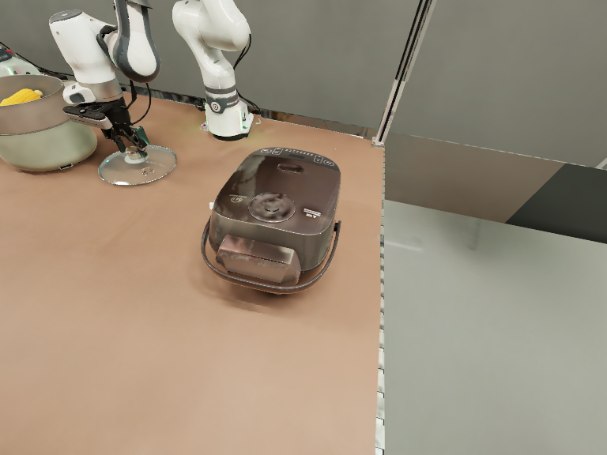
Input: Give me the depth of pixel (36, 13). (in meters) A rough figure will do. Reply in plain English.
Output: Close to 1.55 m.
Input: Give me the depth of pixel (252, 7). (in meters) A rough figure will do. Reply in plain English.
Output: Close to 1.30 m.
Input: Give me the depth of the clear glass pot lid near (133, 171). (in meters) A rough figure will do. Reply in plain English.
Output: Close to 0.78 m.
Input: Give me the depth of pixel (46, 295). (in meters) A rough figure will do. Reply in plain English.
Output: Close to 0.53 m.
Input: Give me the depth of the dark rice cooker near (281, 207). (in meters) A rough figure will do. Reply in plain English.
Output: Close to 0.47 m.
